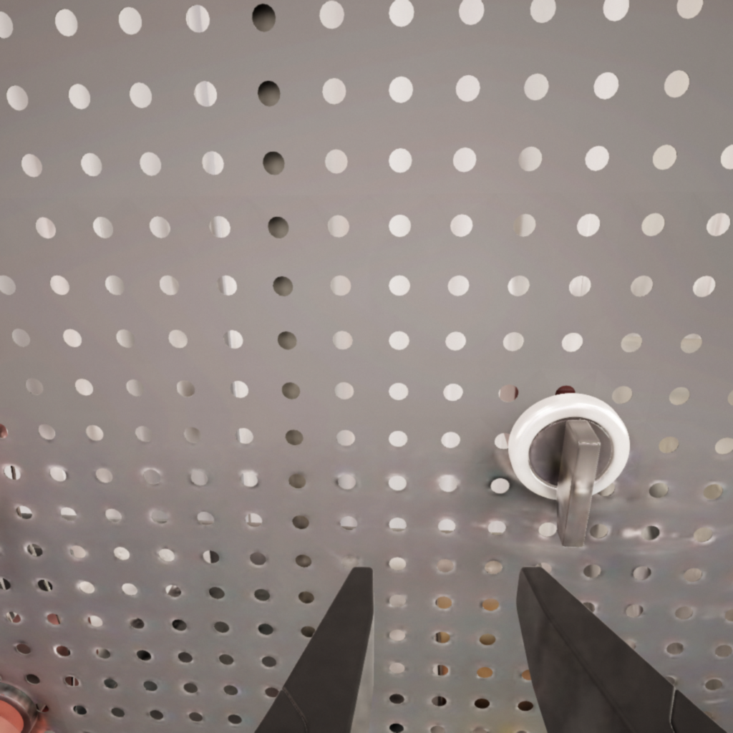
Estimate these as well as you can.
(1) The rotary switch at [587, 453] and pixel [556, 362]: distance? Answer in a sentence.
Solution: My estimate is 27 millimeters.
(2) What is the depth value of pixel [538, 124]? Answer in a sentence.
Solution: It's 137 millimeters away.
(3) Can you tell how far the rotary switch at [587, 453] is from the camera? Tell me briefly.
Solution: Approximately 149 millimeters.
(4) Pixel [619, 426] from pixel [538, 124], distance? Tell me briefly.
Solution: Somewhere around 84 millimeters.
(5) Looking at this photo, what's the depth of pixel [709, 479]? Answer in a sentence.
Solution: The camera is 171 millimeters from pixel [709, 479].
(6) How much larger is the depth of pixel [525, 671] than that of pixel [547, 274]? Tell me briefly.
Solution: Around 434 millimeters deeper.
